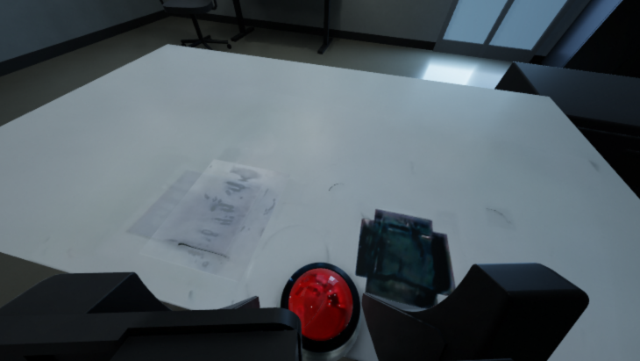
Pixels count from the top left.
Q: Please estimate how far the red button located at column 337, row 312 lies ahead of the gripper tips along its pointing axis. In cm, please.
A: Looks like 5.3 cm.
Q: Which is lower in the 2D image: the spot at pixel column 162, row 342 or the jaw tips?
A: In the 2D image, the spot at pixel column 162, row 342 appears lower than the jaw tips.
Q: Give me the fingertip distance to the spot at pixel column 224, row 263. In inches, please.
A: Looks like 8.9 in.
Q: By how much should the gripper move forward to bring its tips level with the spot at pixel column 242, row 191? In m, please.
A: About 0.276 m along the axis.
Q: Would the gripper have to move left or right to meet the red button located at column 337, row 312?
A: The red button located at column 337, row 312? right.
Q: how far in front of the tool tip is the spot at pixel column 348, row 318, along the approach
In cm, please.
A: 5.5 cm more.
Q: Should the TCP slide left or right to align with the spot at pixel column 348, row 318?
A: Looks like right.
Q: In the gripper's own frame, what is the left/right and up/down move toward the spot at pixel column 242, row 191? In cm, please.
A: It's 13.6 cm left and 2.7 cm down.
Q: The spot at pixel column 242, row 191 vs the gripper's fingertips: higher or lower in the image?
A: The spot at pixel column 242, row 191 is higher in the image.
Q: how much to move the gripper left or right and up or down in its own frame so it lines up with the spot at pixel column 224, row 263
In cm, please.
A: Move 13.6 cm left and 9.8 cm down.
